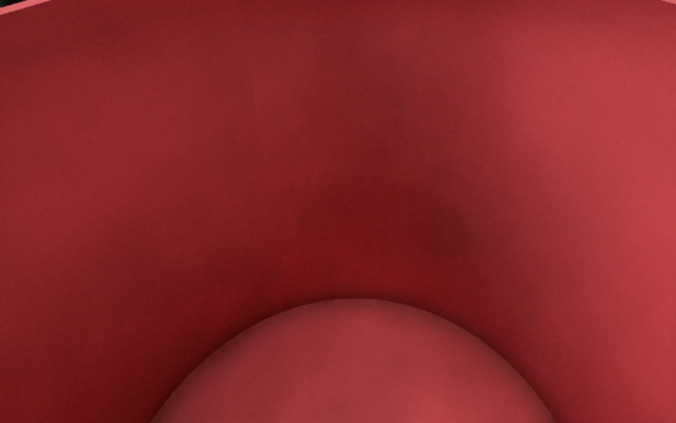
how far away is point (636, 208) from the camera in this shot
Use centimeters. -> About 7.2 cm.
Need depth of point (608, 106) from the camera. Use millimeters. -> It's 69 mm away.
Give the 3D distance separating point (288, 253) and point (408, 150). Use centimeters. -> Around 3.6 cm, point to point.
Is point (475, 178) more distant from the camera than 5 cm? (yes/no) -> yes
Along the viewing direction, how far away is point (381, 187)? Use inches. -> Looks like 3.8 in.
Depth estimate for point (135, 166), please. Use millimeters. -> Close to 73 mm.
